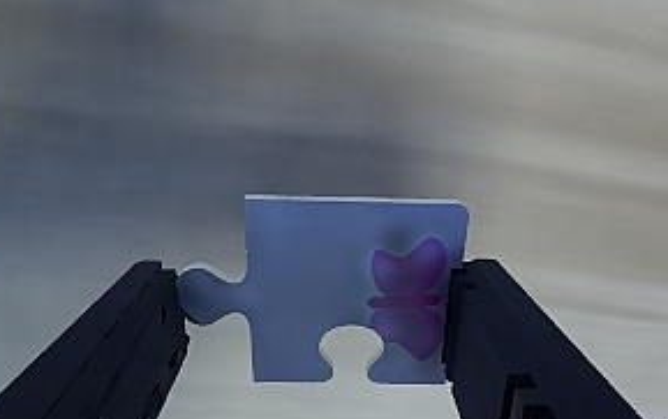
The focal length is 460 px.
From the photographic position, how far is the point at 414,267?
6.3 centimetres

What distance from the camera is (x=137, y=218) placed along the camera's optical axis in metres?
0.125

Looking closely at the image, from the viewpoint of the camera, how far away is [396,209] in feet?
0.199

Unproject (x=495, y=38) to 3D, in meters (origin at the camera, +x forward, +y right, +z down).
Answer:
(0.121, 0.042, -0.043)

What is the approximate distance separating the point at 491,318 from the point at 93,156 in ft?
0.351

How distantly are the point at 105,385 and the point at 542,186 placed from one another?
0.123 meters

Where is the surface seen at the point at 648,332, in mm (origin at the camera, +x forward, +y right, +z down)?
(151, 105, 42)

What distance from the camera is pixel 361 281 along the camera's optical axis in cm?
6.4

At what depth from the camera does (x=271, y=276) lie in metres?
0.064

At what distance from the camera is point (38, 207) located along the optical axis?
0.398 feet

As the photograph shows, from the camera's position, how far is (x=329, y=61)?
0.390 ft

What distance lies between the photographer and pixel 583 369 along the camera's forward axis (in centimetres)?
4.3

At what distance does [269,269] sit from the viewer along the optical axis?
0.063m

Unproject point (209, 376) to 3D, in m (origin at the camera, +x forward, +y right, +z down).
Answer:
(0.139, -0.038, 0.052)
